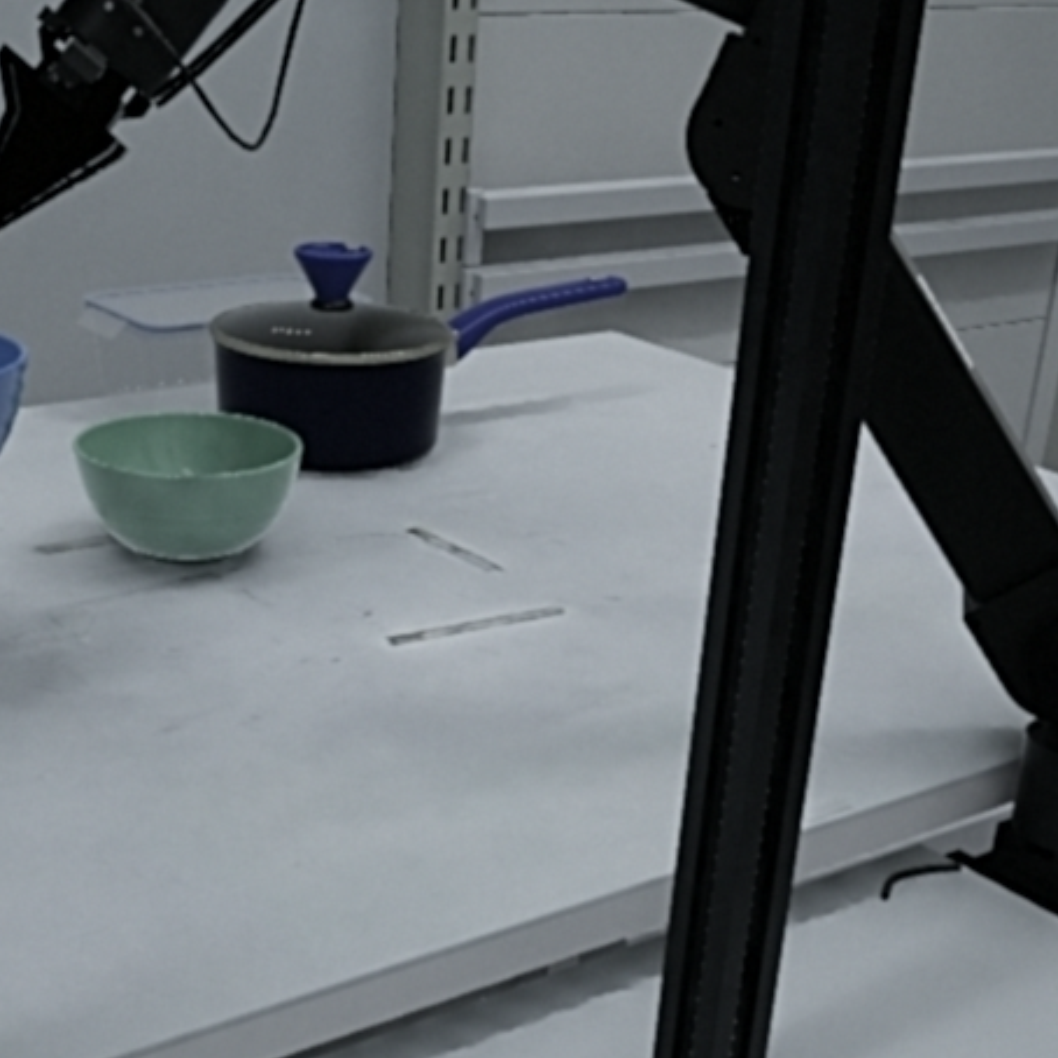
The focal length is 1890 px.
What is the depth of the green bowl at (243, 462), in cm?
105.5
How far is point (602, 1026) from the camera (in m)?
0.756
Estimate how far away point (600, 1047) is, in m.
0.742
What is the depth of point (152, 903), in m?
0.733
